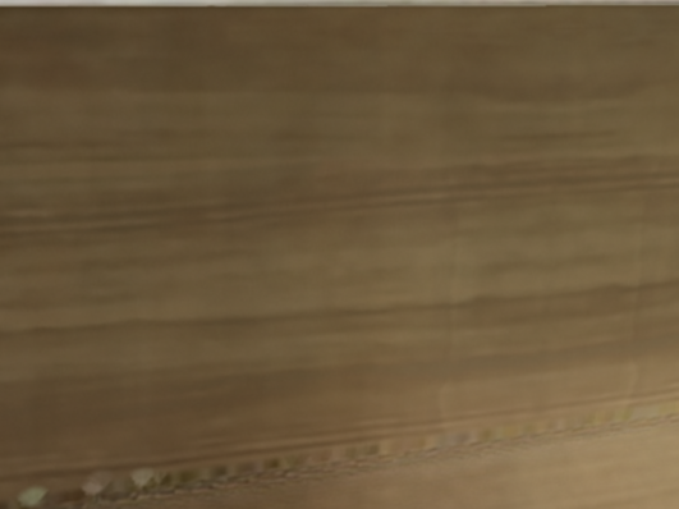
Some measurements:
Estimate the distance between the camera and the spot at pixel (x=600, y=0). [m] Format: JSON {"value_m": 0.180}
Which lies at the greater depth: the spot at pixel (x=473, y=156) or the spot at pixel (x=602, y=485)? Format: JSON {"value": "spot at pixel (x=602, y=485)"}
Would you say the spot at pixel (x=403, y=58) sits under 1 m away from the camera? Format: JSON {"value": true}
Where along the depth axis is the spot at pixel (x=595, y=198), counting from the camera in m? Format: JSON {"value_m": 0.583}
